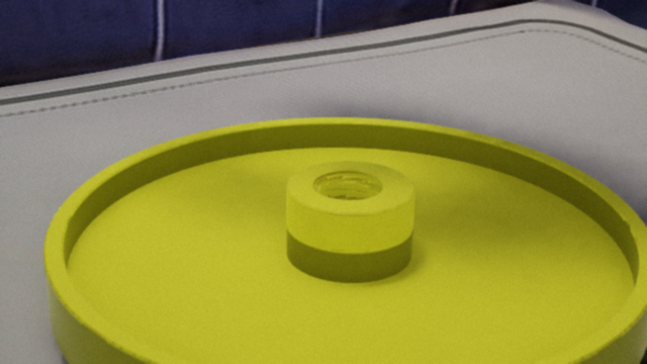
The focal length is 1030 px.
**How much distance separates the camera from the spot at (155,54)? Answer in a sentence.**
It's about 56.1 centimetres away.

**From this vantage point, how far off is the spot at (172,311)? Tell me briefly.**
30.2 centimetres, roughly.

**Along the viewing direction, how far away is the spot at (353,192)? Tell me briefly.**
About 34.3 centimetres from the camera.

**Compute the depth of the spot at (528,167) in camera coordinates. Tell me briefly.**
Looks like 39.0 centimetres.

**is the spot at (72,11) behind the spot at (176,259) depth-wise**
Yes

**Please tell me the depth of the spot at (589,243) as seen from the camera. Tell me briefly.**
Close to 34.7 centimetres.

**how far is it the spot at (72,11) to the spot at (176,259)
Tell me briefly.**
About 23.6 centimetres.

